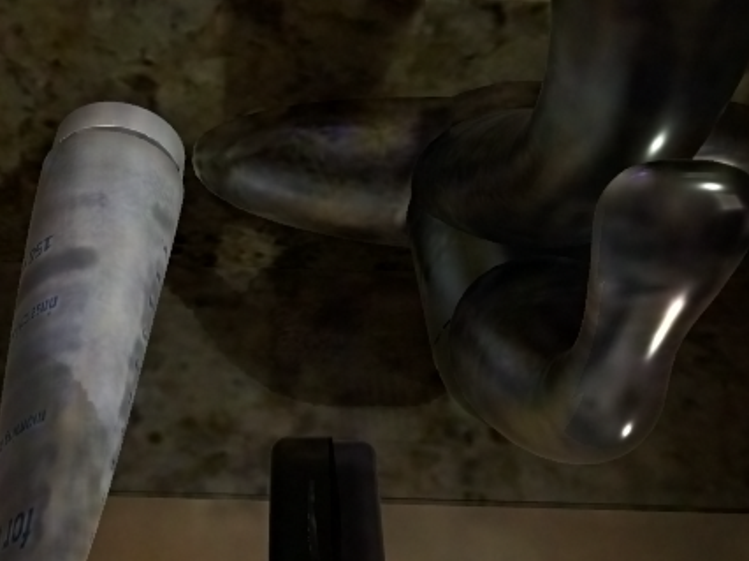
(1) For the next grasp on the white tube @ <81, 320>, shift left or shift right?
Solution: left
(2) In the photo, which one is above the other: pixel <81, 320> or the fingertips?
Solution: pixel <81, 320>
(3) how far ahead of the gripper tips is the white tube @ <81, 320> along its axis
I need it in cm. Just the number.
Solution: 8.5
